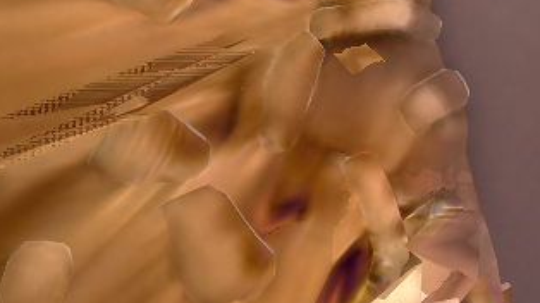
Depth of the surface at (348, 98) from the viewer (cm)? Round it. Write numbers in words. twenty-three centimetres
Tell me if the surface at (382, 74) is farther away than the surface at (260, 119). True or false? true
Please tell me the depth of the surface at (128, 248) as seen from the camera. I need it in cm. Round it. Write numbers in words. fourteen centimetres
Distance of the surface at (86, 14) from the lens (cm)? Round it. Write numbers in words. eleven centimetres
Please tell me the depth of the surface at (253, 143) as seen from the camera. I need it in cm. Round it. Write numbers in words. twenty centimetres
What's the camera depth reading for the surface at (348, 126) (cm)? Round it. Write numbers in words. twenty-two centimetres
